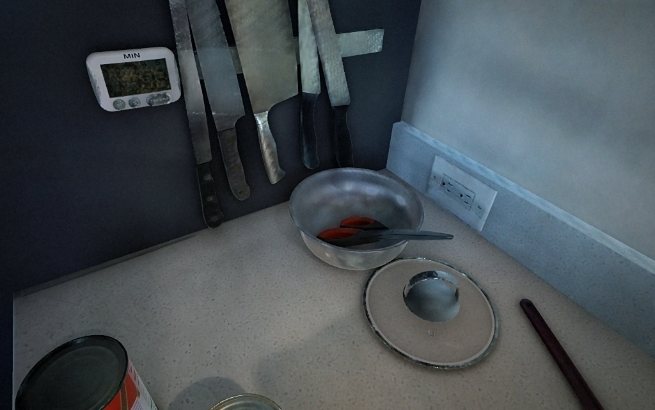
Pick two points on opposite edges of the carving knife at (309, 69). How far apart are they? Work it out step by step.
Real size ≈ 24.0 cm
Endpoints: (308, 6), (311, 169)
Apparent size = sqrt((311 - 308)^2 + (169 - 6)^2) = 163 px
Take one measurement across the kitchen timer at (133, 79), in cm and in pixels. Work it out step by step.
Real size ≈ 5.9 cm
Endpoints: (130, 49), (137, 107)
Apparent size = sqrt((137 - 130)^2 + (107 - 49)^2) = 58 px
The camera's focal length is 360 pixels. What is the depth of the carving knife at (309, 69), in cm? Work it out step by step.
Depth = focal length * real size / apparent size = 360 * 24.0 / 163 = 53.0 cm
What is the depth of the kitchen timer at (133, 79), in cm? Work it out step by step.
Depth = focal length * real size / apparent size = 360 * 5.9 / 58 = 36.6 cm
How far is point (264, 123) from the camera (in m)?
0.514
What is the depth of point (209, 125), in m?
0.495
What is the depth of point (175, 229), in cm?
55.6
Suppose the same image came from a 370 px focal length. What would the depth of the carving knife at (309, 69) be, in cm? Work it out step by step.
Depth = focal length * real size / apparent size = 370 * 24.0 / 163 = 54.5 cm
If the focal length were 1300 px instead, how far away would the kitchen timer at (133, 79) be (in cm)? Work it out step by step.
Depth = focal length * real size / apparent size = 1300 * 5.9 / 58 = 132.2 cm
